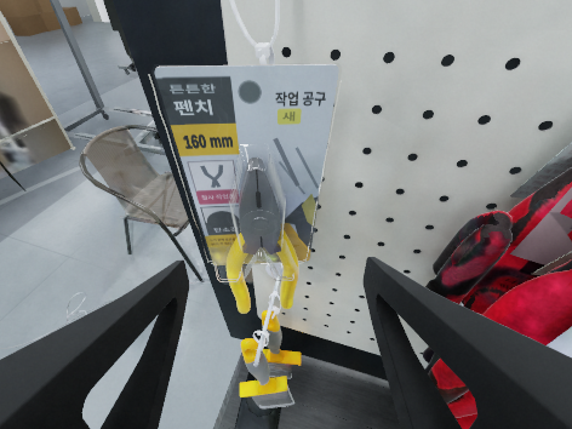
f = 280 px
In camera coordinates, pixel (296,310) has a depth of 37.1 cm.
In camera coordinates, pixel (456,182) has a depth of 19.5 cm.
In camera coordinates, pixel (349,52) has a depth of 15.9 cm.
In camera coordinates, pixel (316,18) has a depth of 15.2 cm.
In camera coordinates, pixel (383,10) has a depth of 14.3 cm.
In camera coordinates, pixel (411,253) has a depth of 24.9 cm.
